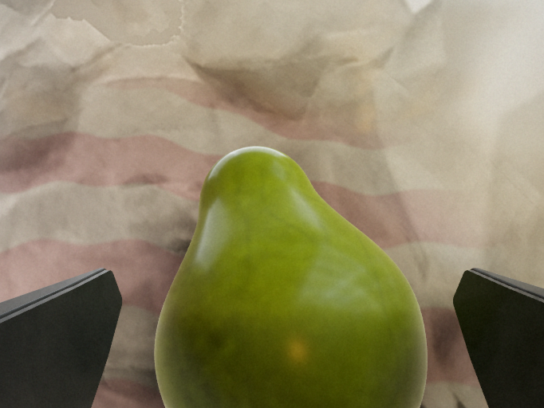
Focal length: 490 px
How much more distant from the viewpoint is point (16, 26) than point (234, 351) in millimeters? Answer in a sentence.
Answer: The depth gap between point (234, 351) and the farther point (16, 26) is 76 millimeters.
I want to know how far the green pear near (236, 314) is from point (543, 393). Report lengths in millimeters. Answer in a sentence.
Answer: The real-world distance between the green pear near (236, 314) and point (543, 393) is approximately 54 millimeters.
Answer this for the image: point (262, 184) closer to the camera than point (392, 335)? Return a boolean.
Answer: False
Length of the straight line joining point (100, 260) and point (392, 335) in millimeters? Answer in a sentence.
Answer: The straight-line distance between point (100, 260) and point (392, 335) is 97 millimeters.
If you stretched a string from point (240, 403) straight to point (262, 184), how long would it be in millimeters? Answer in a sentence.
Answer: Measured point to point, point (240, 403) and point (262, 184) are 55 millimeters apart.
